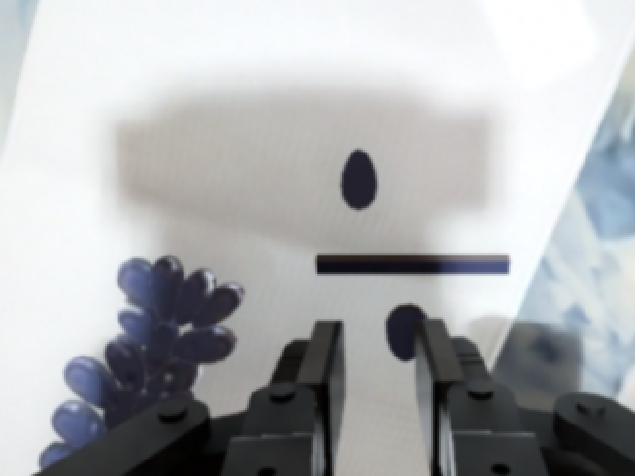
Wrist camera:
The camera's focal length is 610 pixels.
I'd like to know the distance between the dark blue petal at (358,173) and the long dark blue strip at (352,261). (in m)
0.023 m
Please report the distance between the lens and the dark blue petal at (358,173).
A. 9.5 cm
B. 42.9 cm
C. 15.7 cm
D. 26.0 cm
C.
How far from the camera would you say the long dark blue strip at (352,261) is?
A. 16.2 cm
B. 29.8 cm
A.
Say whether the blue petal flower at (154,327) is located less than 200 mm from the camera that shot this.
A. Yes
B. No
A.
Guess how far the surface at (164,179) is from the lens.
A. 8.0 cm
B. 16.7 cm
B.
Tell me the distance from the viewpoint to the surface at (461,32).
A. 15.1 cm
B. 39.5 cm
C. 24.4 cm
A.
